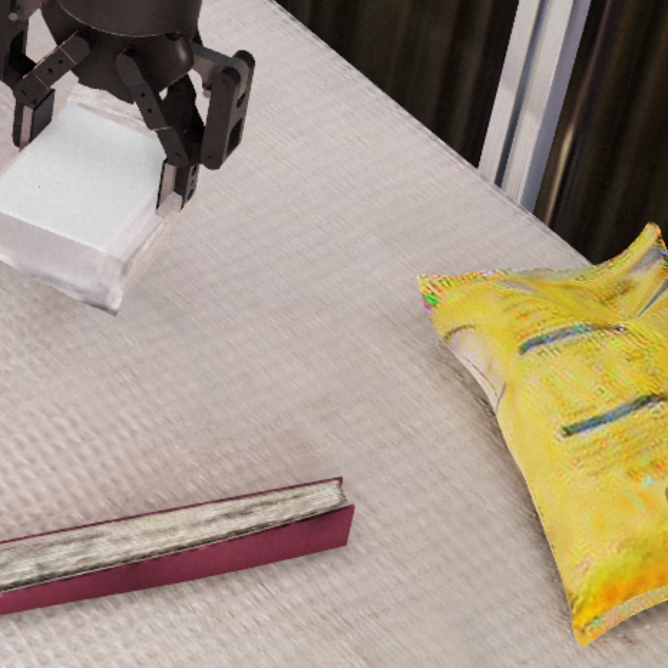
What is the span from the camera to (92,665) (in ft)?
3.523

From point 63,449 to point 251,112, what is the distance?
30.4 centimetres

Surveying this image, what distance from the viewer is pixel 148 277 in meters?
1.274

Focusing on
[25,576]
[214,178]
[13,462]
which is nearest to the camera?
[25,576]

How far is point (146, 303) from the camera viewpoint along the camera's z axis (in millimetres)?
1259

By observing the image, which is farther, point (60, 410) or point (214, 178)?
point (214, 178)

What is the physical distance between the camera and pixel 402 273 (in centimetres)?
130.8

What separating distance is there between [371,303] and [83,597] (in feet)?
0.889

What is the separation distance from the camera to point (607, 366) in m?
1.182

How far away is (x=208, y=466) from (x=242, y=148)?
25.9 cm

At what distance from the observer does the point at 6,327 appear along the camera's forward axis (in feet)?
4.033

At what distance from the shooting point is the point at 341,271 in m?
1.302

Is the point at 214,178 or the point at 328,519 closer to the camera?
the point at 328,519

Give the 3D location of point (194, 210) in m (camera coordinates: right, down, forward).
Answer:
(-0.078, -0.069, 1.322)

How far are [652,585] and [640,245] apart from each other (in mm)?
234

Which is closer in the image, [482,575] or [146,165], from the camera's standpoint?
[482,575]

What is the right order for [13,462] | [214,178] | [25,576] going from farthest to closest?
[214,178], [13,462], [25,576]

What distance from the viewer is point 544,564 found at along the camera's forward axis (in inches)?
45.72

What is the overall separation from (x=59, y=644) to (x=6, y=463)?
116 mm

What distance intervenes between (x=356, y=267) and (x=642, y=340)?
0.187 metres

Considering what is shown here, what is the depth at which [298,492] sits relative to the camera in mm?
1135

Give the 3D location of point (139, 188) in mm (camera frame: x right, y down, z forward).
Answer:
(-100, -75, 1211)

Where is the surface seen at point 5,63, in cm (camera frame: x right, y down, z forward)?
(-16.8, -13.8, 120.4)
